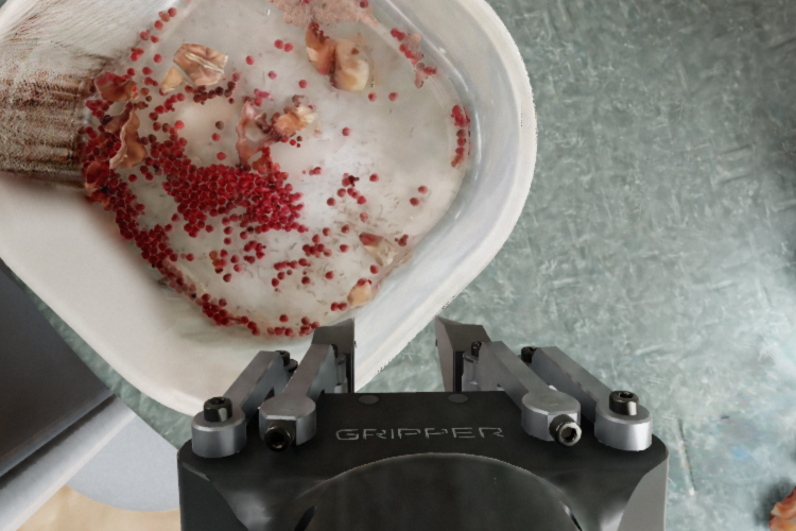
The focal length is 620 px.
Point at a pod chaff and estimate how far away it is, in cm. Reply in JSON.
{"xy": [136, 150], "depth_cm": 32.1}
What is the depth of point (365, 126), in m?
0.321
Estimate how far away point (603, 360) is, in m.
0.329
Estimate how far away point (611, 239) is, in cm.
32.4
